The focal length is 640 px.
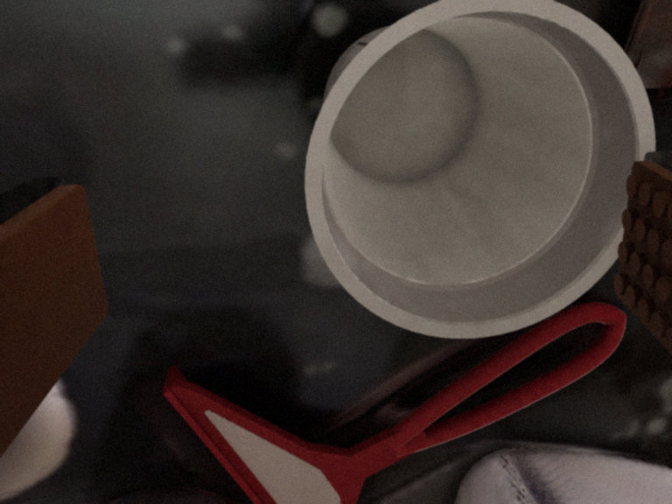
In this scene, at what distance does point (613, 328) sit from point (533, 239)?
11.3 centimetres

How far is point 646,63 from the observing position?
0.201 m

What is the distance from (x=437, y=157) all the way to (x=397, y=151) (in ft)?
0.047

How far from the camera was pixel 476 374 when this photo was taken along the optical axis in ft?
0.811

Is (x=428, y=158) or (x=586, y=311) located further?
(x=586, y=311)

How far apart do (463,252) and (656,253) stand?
9.2 cm

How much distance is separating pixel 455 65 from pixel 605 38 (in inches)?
3.74

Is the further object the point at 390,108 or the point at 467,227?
the point at 390,108

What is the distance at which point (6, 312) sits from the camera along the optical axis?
6.7cm

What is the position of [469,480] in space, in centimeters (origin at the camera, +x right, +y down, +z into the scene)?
(5.6, 9.7, 26.9)

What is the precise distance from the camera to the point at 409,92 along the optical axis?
21.3 cm

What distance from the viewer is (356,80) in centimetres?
11.8

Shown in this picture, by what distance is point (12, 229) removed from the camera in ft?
0.231

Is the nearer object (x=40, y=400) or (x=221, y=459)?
(x=40, y=400)

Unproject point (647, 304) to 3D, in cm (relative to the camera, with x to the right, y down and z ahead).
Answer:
(4.0, 0.7, 8.1)

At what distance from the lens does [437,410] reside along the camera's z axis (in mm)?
249

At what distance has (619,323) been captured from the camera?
24.8 centimetres
